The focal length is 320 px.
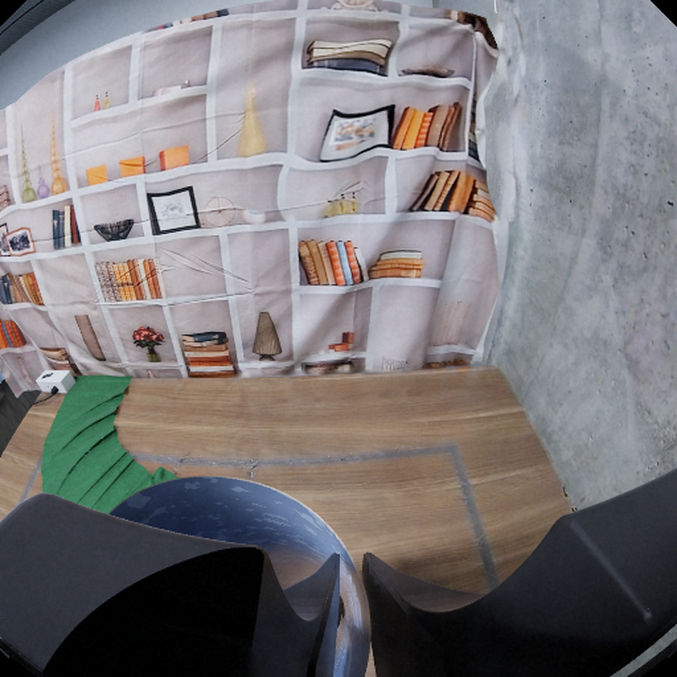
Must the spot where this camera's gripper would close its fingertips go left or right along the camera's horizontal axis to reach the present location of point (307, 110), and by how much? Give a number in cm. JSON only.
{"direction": "left", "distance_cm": 6.3}

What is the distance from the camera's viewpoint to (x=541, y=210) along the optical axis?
56.4 cm

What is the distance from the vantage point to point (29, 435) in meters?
0.581

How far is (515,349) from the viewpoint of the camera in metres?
0.744

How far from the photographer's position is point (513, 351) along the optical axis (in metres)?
0.751

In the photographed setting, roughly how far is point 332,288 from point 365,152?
0.996 feet

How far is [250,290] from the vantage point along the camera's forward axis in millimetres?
695

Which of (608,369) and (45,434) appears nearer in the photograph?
(608,369)

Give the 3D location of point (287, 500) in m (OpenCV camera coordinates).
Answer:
(-0.018, 0.058, 0.102)

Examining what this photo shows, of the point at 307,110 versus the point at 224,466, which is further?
the point at 224,466

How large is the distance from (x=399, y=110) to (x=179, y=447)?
0.851 meters

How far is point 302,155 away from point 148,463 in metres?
0.718

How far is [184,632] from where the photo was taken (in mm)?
16

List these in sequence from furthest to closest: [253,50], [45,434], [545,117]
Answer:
1. [45,434]
2. [545,117]
3. [253,50]

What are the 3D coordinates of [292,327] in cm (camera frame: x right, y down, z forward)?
(-11.0, -2.7, 75.8)

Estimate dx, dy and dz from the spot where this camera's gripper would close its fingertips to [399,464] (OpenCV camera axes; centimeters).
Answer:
(11.9, 16.7, 49.2)

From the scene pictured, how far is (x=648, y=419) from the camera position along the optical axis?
310 mm

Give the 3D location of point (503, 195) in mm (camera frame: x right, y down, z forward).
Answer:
(442, -385, 712)

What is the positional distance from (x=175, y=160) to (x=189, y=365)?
0.523 meters

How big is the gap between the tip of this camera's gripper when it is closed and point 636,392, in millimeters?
529

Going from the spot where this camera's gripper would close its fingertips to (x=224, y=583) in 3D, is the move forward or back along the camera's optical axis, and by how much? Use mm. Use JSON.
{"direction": "back", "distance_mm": 85}

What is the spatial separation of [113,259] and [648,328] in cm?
105.6

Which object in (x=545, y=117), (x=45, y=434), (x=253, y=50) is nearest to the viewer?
(x=253, y=50)

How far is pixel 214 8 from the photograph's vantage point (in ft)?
2.322

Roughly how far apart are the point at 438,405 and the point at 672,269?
0.576m

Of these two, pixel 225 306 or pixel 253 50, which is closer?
pixel 253 50

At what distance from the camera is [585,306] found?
18.48 inches
